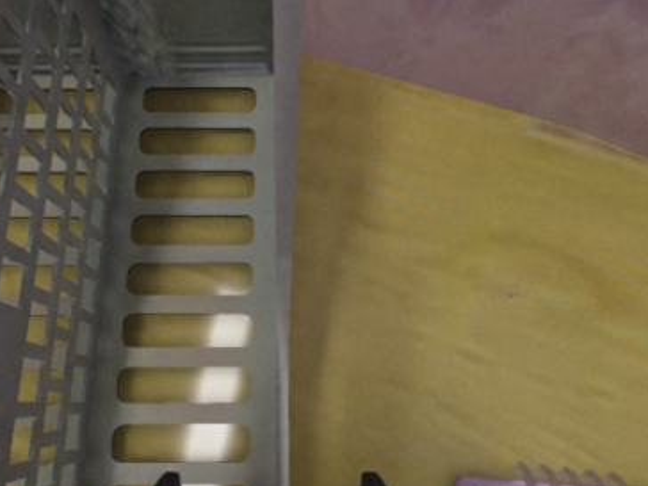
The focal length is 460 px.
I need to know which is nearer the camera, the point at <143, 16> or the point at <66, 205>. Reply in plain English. The point at <66, 205> is in front.
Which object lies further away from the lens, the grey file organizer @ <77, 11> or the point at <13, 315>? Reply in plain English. Probably the grey file organizer @ <77, 11>.
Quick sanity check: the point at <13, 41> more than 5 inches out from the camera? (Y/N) Y
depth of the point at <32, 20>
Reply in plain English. It's roughly 5.7 inches from the lens.
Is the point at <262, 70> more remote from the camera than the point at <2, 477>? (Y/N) Y
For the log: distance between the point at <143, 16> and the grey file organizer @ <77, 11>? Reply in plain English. Roughly 1.2 inches.
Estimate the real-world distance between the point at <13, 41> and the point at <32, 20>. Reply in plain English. The distance is about 3.4 inches.
